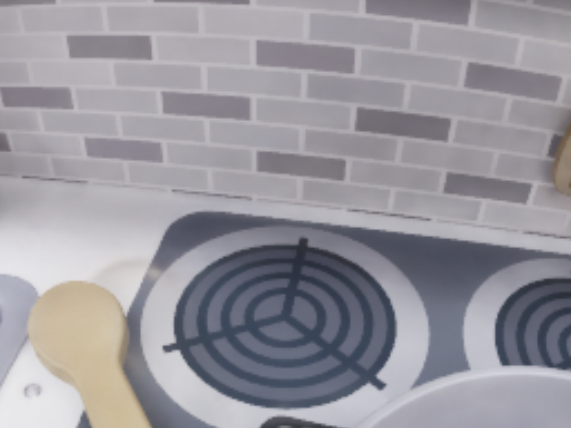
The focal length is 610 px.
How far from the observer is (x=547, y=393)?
152mm

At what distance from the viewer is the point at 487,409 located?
6.18 inches

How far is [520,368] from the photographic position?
0.151m

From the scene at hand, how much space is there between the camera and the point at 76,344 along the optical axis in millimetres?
217

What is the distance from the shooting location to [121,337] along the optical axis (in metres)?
0.221

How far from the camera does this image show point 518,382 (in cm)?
15.1
